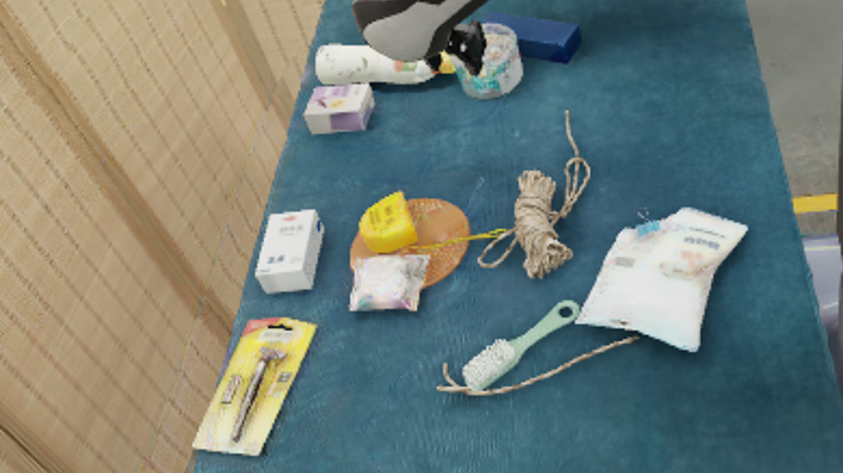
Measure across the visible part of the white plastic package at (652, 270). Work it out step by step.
True size ≈ 12.7 cm
Endpoints: (608, 252), (708, 294)
Size in the image = √((708 − 608)² + (294 − 252)²) = 108 px
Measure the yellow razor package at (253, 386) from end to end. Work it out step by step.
True size ≈ 18.3 cm
Endpoints: (224, 450), (285, 317)
Size in the image = √((285 − 224)² + (450 − 317)²) = 146 px
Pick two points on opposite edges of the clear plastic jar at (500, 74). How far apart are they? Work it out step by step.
True size ≈ 9.3 cm
Endpoints: (461, 86), (522, 68)
Size in the image = √((522 − 461)² + (86 − 68)²) = 64 px
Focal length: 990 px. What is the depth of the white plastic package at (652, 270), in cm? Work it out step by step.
Depth = focal length × true size ÷ size in the image = 990 × 12.7 ÷ 108 = 116.4 cm
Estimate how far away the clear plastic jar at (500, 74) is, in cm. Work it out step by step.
Depth = focal length × true size ÷ size in the image = 990 × 9.3 ÷ 64 = 143.9 cm
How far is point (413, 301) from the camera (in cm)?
120.1
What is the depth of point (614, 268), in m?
1.131
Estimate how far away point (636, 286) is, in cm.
110.6
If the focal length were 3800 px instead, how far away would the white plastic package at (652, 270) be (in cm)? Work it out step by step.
Depth = focal length × true size ÷ size in the image = 3800 × 12.7 ÷ 108 = 446.9 cm
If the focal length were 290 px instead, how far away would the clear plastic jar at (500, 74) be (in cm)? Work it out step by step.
Depth = focal length × true size ÷ size in the image = 290 × 9.3 ÷ 64 = 42.1 cm
